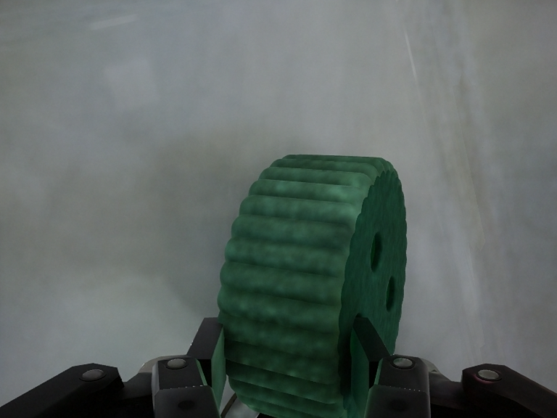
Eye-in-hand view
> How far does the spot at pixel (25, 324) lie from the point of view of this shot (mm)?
212 mm
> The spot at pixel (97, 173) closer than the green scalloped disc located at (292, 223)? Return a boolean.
false
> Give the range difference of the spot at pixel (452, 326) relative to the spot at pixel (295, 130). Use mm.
39 mm
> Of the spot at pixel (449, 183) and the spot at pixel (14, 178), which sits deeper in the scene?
the spot at pixel (449, 183)
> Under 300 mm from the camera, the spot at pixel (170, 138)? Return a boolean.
true
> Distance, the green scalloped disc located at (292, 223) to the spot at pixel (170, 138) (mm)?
91 mm
